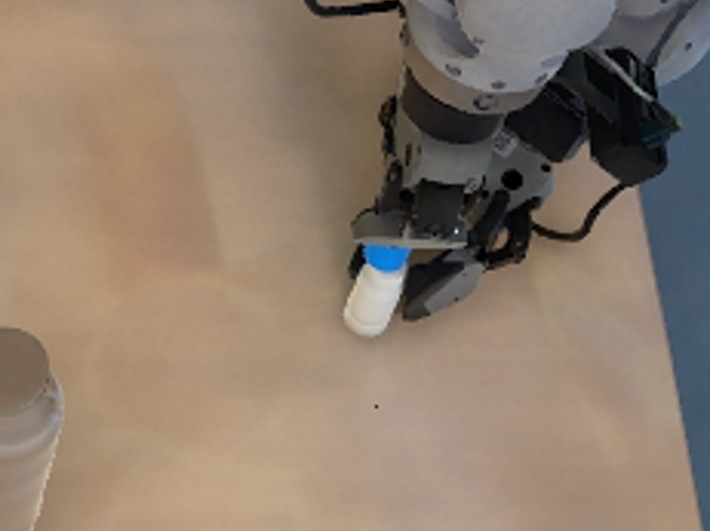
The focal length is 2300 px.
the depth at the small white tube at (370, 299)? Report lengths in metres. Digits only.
1.30

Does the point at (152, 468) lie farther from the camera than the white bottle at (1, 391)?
Yes

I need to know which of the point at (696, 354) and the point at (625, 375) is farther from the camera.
point at (696, 354)

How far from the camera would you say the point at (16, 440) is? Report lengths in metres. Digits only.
1.07

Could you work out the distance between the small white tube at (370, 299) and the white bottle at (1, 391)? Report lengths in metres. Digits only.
0.30

